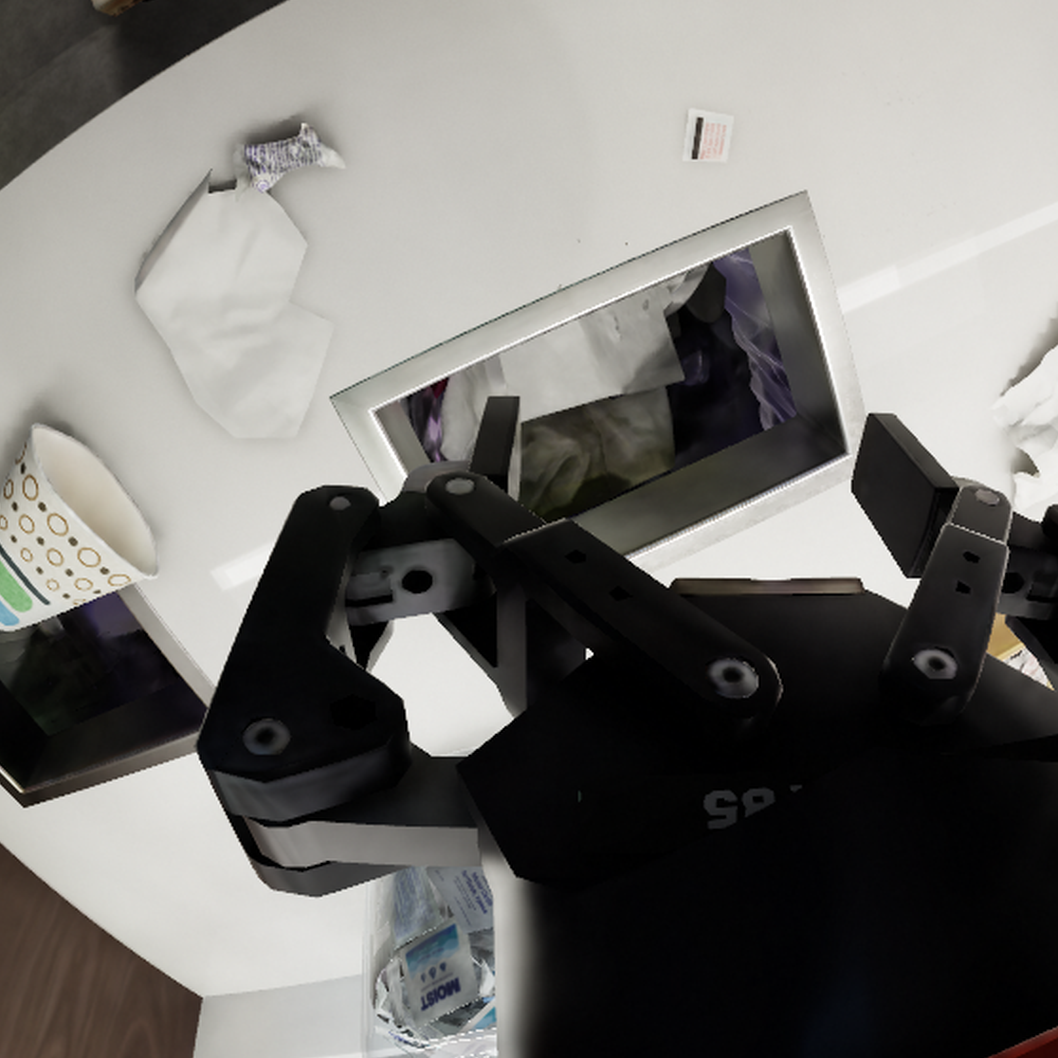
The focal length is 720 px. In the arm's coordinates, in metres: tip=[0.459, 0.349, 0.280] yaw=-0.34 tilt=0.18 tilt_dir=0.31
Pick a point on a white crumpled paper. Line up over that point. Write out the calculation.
White crumpled paper: pixel (251, 382)
Where the gripper would land: (559, 282)
Gap right in the image ≈ -0.166 m
Gap up in the image ≈ -0.050 m
Image right, in the arm's axes = (cos(yaw), sin(yaw)) = (cos(-0.34), sin(-0.34)) = (0.943, -0.333)
Image up, in the arm's axes = (-sin(yaw), cos(yaw)) = (0.333, 0.943)
Move = gap right × image right + gap up × image up = -0.166 × (0.943, -0.333) + (-0.050) × (0.333, 0.943) = (-0.173, 0.008) m
New position = tip + move = (0.459, 0.349) + (-0.173, 0.008) = (0.286, 0.357) m
Length of the move = √((-0.173)² + 0.008²) = 0.173 m
Already lined up (within 0.02 m)? 0.173 ≥ 0.02, so no
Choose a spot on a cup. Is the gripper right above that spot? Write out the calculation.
Cup: pixel (46, 507)
Where the gripper would land: (559, 282)
Gap right in the image ≈ -0.285 m
Gap up in the image ≈ -0.103 m
Image right, in the arm's axes = (cos(yaw), sin(yaw)) = (cos(-0.34), sin(-0.34)) = (0.943, -0.333)
Image up, in the arm's axes = (-sin(yaw), cos(yaw)) = (0.333, 0.943)
Move = gap right × image right + gap up × image up = -0.285 × (0.943, -0.333) + (-0.103) × (0.333, 0.943) = (-0.303, -0.002) m
New position = tip + move = (0.459, 0.349) + (-0.303, -0.002) = (0.156, 0.347) m
Length of the move = √((-0.303)² + (-0.002)²) = 0.303 m
Lined up (within 0.02 m)? 0.303 ≥ 0.02, so no
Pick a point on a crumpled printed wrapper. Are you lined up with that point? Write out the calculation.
Crumpled printed wrapper: pixel (289, 152)
Where the gripper would land: (559, 282)
Gap right in the image ≈ -0.138 m
Gap up in the image ≈ 0.069 m
Image right, in the arm's axes = (cos(yaw), sin(yaw)) = (cos(-0.34), sin(-0.34)) = (0.943, -0.333)
Image up, in the arm's axes = (-sin(yaw), cos(yaw)) = (0.333, 0.943)
Move = gap right × image right + gap up × image up = -0.138 × (0.943, -0.333) + 0.069 × (0.333, 0.943) = (-0.107, 0.111) m
New position = tip + move = (0.459, 0.349) + (-0.107, 0.111) = (0.352, 0.460) m
Length of the move = √((-0.107)² + 0.111²) = 0.154 m
Lined up (within 0.02 m)? 0.154 ≥ 0.02, so no
